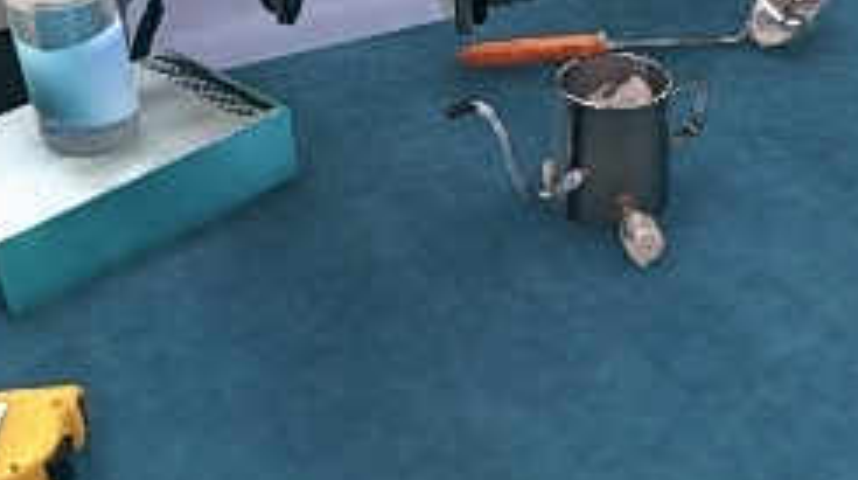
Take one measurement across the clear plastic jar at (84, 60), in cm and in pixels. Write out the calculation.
Real size ≈ 5.2 cm
Edge pixels: (24, 76), (125, 50)
Apparent size = √((125 - 24)² + (76 - 50)²) = 104 px
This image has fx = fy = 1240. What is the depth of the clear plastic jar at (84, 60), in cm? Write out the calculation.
Distance = focal length · real size / apparent size = 1240 · 5.2 / 104 = 62.0 cm
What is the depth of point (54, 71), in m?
0.645
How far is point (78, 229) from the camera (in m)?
0.644
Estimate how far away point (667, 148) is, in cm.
69.5
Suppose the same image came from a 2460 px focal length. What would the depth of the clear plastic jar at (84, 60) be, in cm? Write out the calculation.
Distance = focal length · real size / apparent size = 2460 · 5.2 / 104 = 123.0 cm
